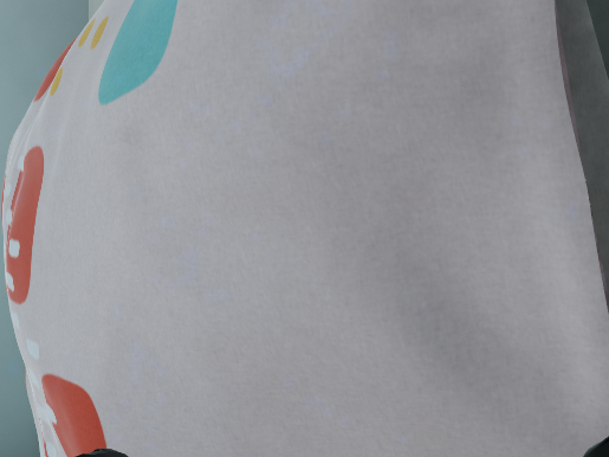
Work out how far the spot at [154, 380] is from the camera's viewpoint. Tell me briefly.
The spot at [154, 380] sits 257 mm from the camera.

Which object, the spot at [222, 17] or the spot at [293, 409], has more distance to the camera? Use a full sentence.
Of the spot at [222, 17] and the spot at [293, 409], the more remote from the camera is the spot at [293, 409].

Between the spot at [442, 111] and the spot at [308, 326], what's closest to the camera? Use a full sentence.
Of the spot at [442, 111] and the spot at [308, 326], the lower depth value goes to the spot at [442, 111].

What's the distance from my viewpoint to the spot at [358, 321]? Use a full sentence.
From the lens, the spot at [358, 321] is about 209 mm away.

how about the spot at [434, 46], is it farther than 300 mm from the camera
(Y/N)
N

